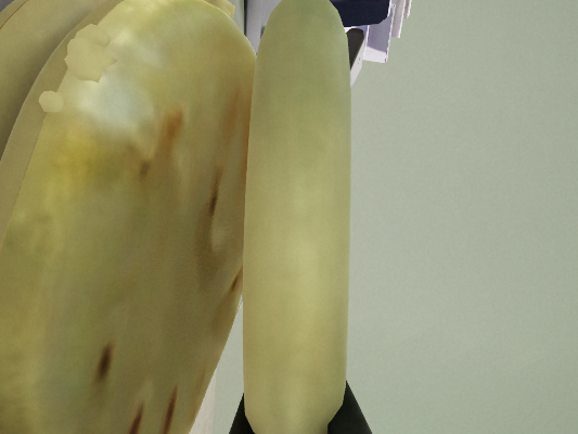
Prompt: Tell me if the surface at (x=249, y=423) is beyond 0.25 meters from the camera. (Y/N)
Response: N

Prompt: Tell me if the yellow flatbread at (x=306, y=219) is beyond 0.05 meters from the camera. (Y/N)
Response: Y

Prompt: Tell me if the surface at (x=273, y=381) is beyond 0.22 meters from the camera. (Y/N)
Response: N

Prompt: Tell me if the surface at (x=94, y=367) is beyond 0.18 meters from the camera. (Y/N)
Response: N

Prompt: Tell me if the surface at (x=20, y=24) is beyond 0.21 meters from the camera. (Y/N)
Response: N

